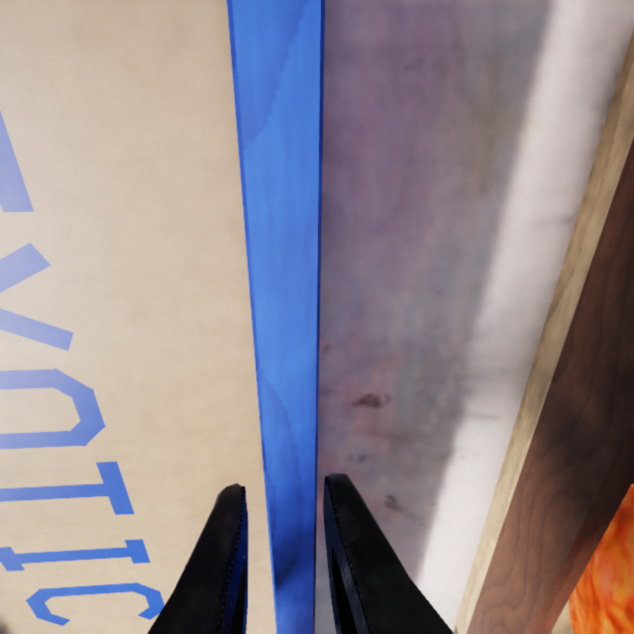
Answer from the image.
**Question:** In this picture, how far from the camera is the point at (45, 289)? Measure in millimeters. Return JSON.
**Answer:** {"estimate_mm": 79}

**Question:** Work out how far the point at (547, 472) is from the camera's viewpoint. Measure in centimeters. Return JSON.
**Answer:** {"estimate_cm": 10.2}

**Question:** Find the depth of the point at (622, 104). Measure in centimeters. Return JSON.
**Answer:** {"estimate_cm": 7.4}

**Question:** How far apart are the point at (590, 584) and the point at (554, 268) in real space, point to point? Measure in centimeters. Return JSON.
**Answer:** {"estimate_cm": 7.8}

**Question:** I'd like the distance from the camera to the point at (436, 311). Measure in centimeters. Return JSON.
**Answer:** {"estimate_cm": 9.7}

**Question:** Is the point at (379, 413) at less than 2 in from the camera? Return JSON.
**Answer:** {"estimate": false}

